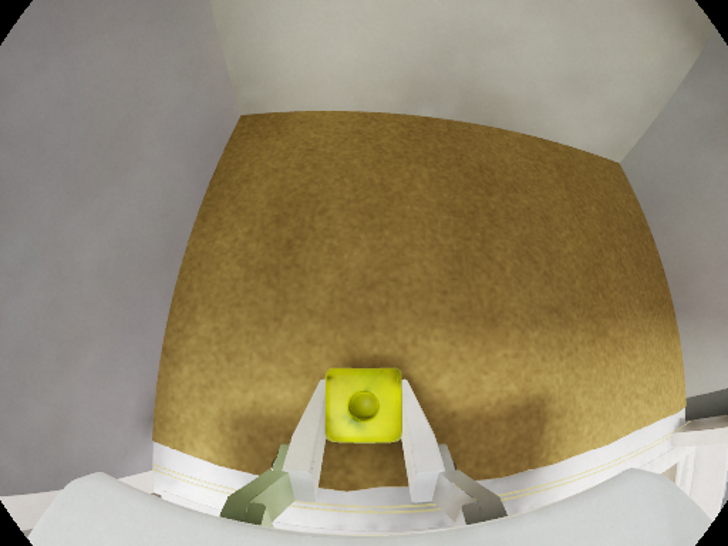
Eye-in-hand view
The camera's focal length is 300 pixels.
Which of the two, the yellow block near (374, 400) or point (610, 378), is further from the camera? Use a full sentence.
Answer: From the camera's viewpoint, the farther of the yellow block near (374, 400) and point (610, 378) is point (610, 378).
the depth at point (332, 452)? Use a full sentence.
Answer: Relative to the camera, point (332, 452) sits at a depth of 149 mm.
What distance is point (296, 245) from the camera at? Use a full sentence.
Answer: From the lens, point (296, 245) is about 203 mm away.
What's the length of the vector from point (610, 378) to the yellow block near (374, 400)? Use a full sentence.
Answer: A straight line from point (610, 378) to the yellow block near (374, 400) would be 192 mm long.
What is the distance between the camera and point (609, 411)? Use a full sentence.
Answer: Relative to the camera, point (609, 411) sits at a depth of 154 mm.
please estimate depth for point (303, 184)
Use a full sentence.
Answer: Measured from the camera, point (303, 184) is 225 mm away.
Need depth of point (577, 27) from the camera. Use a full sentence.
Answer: The depth of point (577, 27) is 141 mm.
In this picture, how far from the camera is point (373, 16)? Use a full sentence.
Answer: The camera is separated from point (373, 16) by 172 mm.
